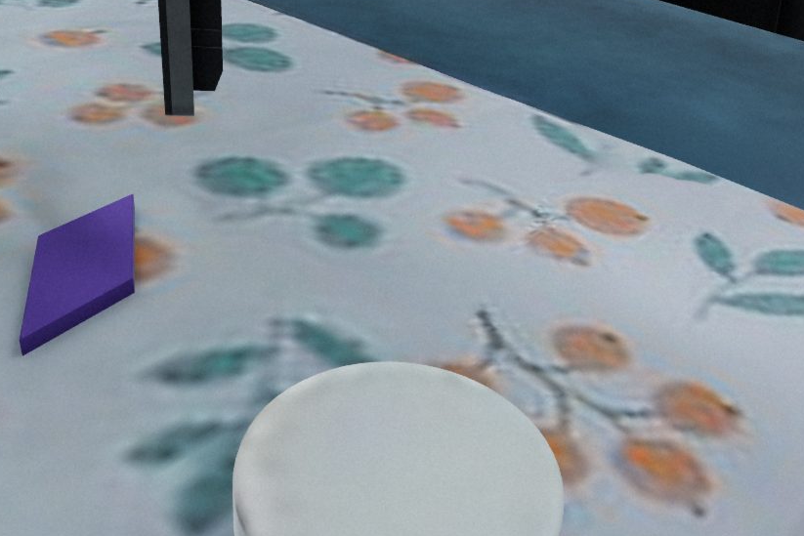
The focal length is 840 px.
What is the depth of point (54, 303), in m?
0.20
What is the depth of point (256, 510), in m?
0.12
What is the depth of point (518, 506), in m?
0.13
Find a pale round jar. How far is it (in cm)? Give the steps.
Position in the image: (401, 500)
Endpoints: (233, 519), (562, 519)
Size in the image = 562 - 233 = 329 px
True size ≈ 5.0 cm
Depth = focal length * true size / size in the image = 840 * 5.0 / 329 = 12.8 cm
